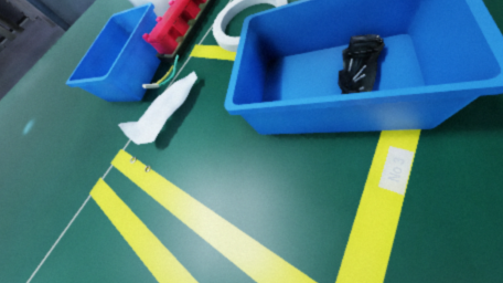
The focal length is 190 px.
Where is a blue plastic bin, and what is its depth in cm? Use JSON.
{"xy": [120, 60], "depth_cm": 23.7}
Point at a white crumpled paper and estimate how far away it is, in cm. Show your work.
Pixel: (146, 135)
Endpoints: (129, 138), (188, 93)
Size in the image = sqrt((188 - 129)**2 + (138 - 93)**2) = 74 px
Actual size ~ 7.9 cm
Distance = focal length * actual size / size in the image = 190 * 7.9 / 74 = 20.3 cm
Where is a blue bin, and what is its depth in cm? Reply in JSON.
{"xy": [455, 35], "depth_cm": 11.2}
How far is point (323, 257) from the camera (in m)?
0.12
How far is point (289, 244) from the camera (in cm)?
12.9
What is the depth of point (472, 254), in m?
0.10
